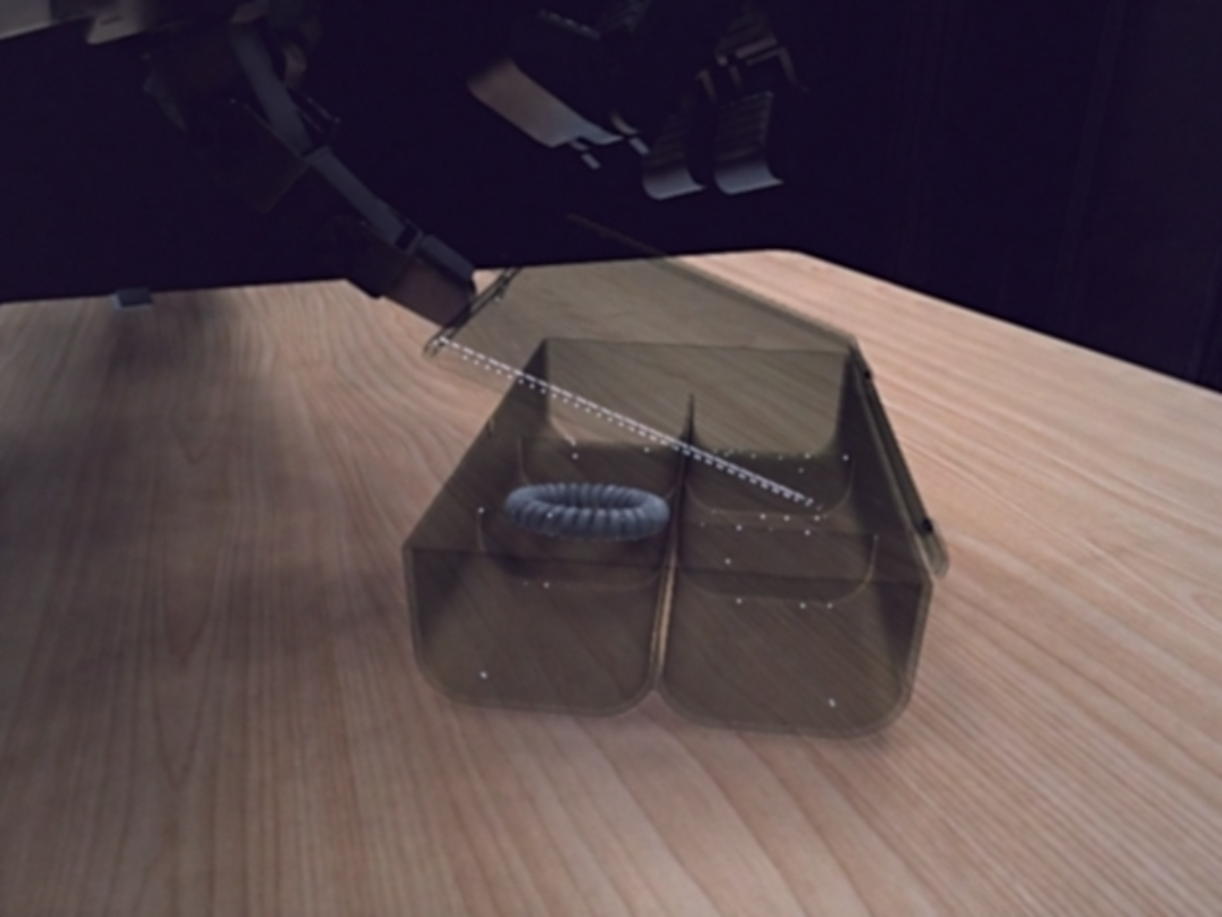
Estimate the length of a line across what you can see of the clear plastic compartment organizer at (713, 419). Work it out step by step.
Physical size: about 12.9 cm
Opposite edges: (463, 456), (920, 496)
Size in pixels = sqrt((920 - 463)^2 + (496 - 456)^2) = 459 px
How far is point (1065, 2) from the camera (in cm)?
152.6
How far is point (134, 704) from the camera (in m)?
0.240
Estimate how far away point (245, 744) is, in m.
0.227
